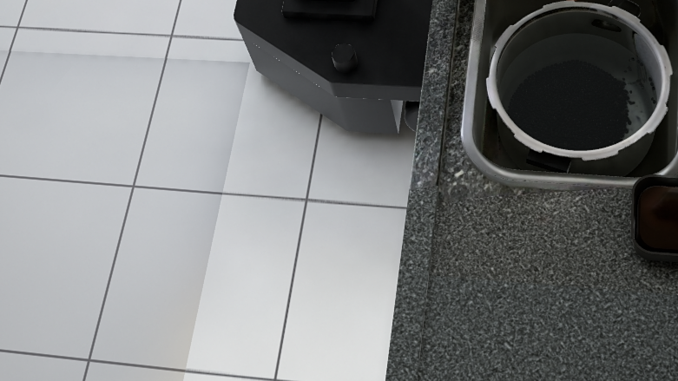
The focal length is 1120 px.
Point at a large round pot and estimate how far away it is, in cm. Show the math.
Location: (571, 104)
Edges: (486, 78), (670, 90)
Apparent size = sqrt((670 - 486)^2 + (90 - 78)^2) = 184 px
True size ≈ 31.3 cm
Distance = focal length * true size / apparent size = 1120 * 31.3 / 184 = 190.5 cm
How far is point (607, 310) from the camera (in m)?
1.74
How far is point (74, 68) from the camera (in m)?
3.02
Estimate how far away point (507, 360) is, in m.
1.72
